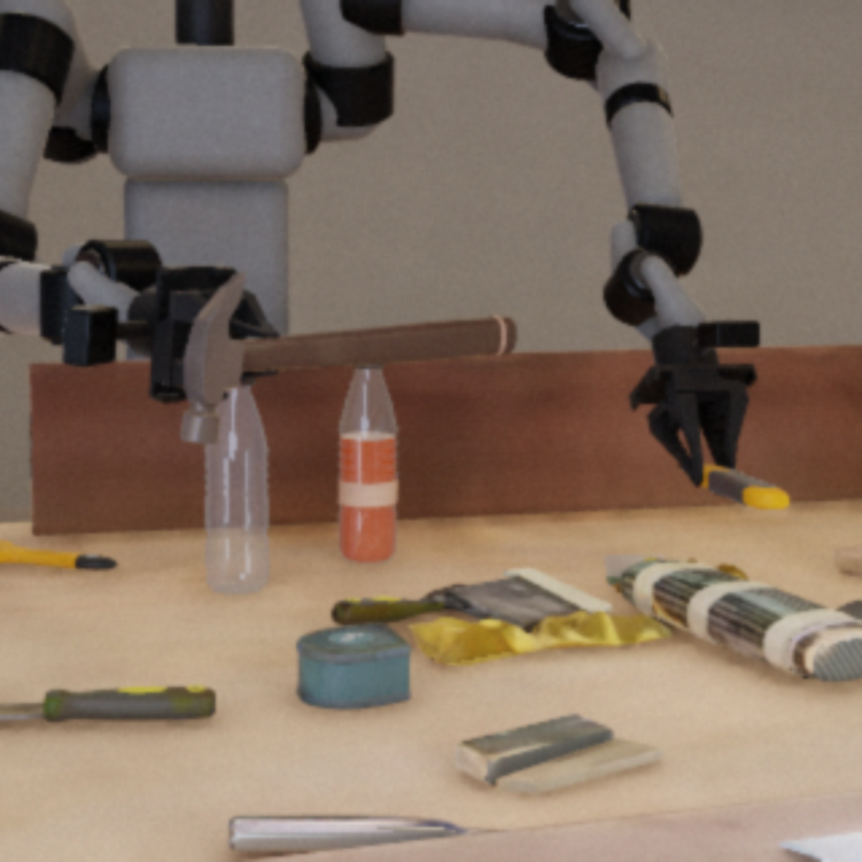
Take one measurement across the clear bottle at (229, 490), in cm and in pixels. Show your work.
Real span ~ 5.1 cm
Edge pixels: (207, 490), (266, 490)
Span in pixels = 266 - 207 = 59 px
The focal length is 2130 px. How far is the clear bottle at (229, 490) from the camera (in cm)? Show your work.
Distance from the camera = focal length * real span / span in pixels = 2130 * 5.1 / 59 = 184.1 cm
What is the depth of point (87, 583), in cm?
191.3
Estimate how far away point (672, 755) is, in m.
1.440
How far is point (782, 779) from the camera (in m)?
1.392
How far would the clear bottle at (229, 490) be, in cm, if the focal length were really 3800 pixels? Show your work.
Distance from the camera = focal length * real span / span in pixels = 3800 * 5.1 / 59 = 328.5 cm
